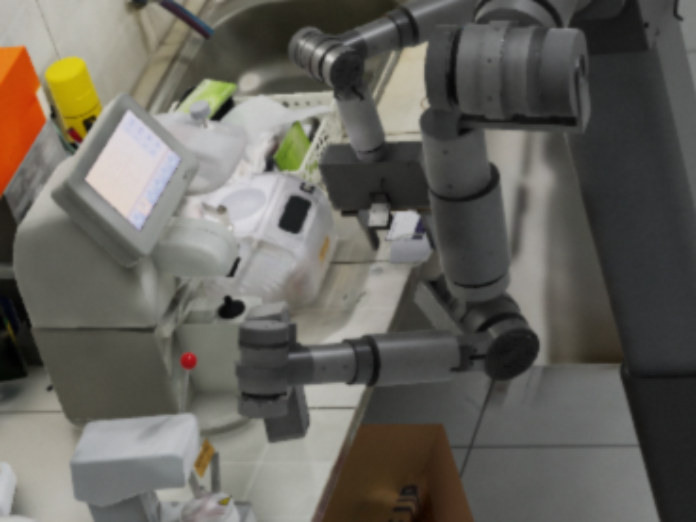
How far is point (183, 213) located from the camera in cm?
340.2

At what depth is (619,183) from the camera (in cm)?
318.9

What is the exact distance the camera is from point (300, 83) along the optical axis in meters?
4.216

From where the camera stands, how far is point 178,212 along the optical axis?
3.259 meters

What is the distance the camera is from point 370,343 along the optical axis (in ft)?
9.335

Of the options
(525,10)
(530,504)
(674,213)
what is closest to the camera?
(525,10)

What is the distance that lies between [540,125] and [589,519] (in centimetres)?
167.2

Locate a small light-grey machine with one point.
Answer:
(146, 453)

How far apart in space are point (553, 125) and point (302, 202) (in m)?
0.840

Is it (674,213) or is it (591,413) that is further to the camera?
(591,413)

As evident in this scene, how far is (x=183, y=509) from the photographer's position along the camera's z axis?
3.077 meters

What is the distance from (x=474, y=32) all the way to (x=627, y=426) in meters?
1.866

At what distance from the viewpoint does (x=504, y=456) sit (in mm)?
4477

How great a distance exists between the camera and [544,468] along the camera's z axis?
14.520ft

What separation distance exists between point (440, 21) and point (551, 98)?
73.5 cm

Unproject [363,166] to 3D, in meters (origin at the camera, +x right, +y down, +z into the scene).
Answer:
(0.020, -0.127, 3.386)

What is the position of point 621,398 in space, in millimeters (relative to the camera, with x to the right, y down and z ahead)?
(486, 245, 4521)

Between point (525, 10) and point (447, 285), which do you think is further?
point (447, 285)
